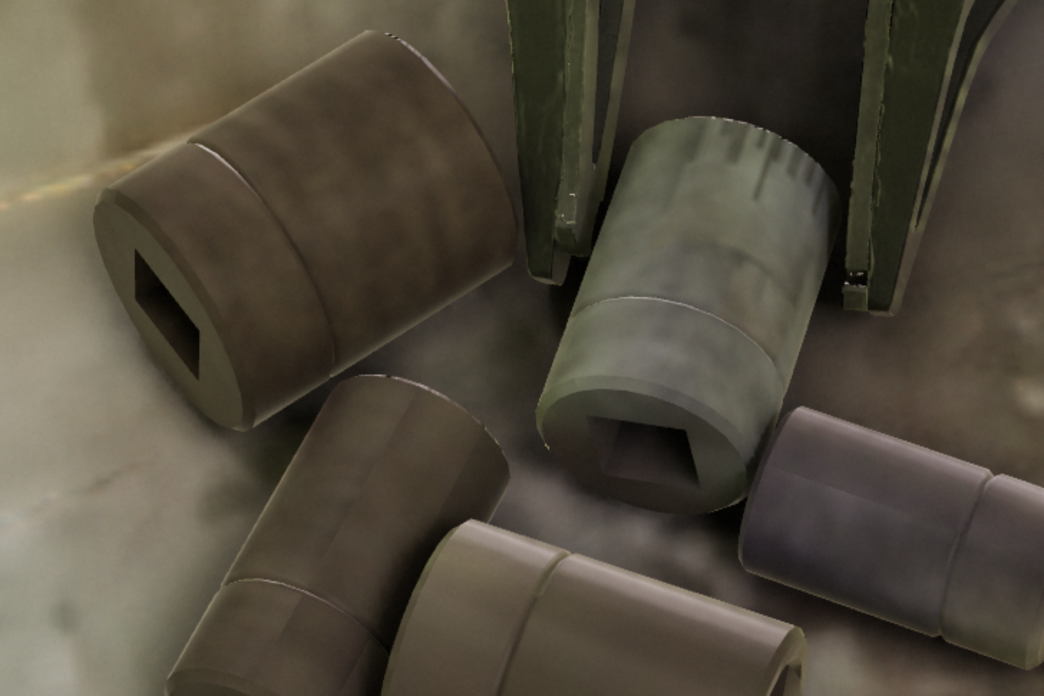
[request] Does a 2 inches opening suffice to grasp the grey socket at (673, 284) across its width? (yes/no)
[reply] yes
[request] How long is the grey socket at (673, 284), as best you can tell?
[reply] 1.8 inches
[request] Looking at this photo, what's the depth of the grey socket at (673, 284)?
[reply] 19.4 inches
